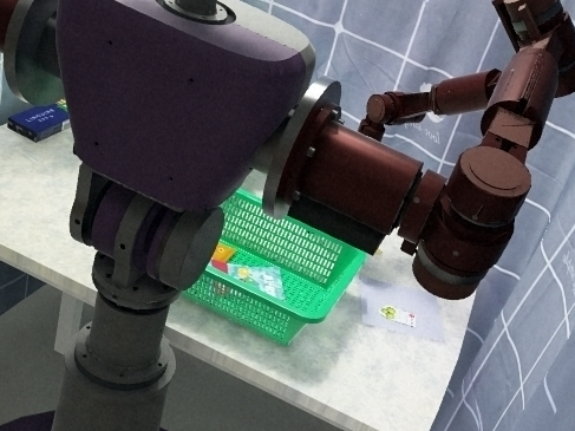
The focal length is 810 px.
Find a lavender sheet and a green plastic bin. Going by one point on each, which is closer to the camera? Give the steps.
Lavender sheet: at (400, 294), depth: about 154.9 cm
Green plastic bin: at (266, 321), depth: about 130.4 cm
Compare the depths: 130.4 < 154.9
Closer: green plastic bin
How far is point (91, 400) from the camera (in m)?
1.160
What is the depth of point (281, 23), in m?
0.954
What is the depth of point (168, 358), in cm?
120.5
